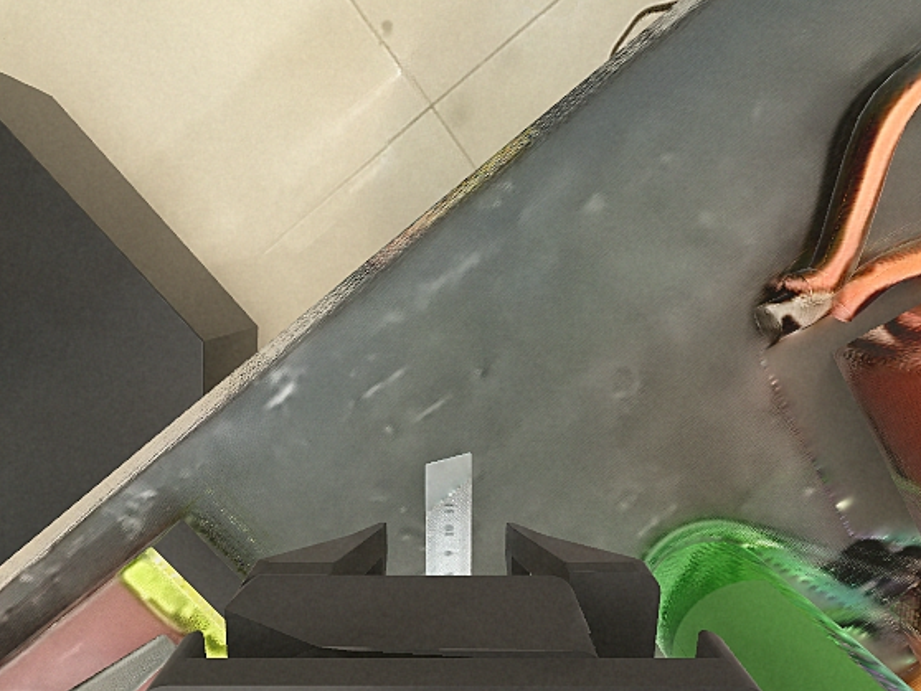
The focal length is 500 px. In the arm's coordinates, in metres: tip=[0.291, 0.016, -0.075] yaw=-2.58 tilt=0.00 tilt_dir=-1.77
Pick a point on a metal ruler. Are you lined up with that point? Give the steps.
Metal ruler: at (444, 554)
Where the gripper would land: (445, 514)
Offset right in the picture ≈ 0.000 m
Offset up in the picture ≈ -0.018 m
Picture right, in the arm's axes = (cos(yaw), sin(yaw)) = (cos(-2.58), sin(-2.58)) = (-0.846, -0.533)
Picture up, in the arm's axes = (-sin(yaw), cos(yaw)) = (0.533, -0.846)
Move = offset right * picture right + offset up * picture up = 0.000 * (-0.846, -0.533) + (-0.018) * (0.533, -0.846) = (-0.010, 0.015) m
Target = tip + move = (0.291, 0.016) + (-0.010, 0.015) = (0.281, 0.031) m
Distance to move = sqrt((-0.010)^2 + 0.015^2) = 0.018 m
Lined up (within 0.02 m)? 0.018 < 0.02, so yes
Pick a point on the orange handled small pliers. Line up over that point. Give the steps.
Orange handled small pliers: at (829, 264)
Where the gripper would land: (445, 514)
Offset right in the picture ≈ 0.130 m
Offset up in the picture ≈ 0.100 m
Picture right, in the arm's axes = (cos(yaw), sin(yaw)) = (cos(-2.58), sin(-2.58)) = (-0.846, -0.533)
Picture up, in the arm's axes = (-sin(yaw), cos(yaw)) = (0.533, -0.846)
Move = offset right * picture right + offset up * picture up = 0.130 * (-0.846, -0.533) + 0.100 * (0.533, -0.846) = (-0.057, -0.154) m
Target = tip + move = (0.291, 0.016) + (-0.057, -0.154) = (0.234, -0.138) m
Distance to move = sqrt((-0.057)^2 + (-0.154)^2) = 0.164 m
Lined up already (within 0.02 m)? 0.164 >= 0.02, so no
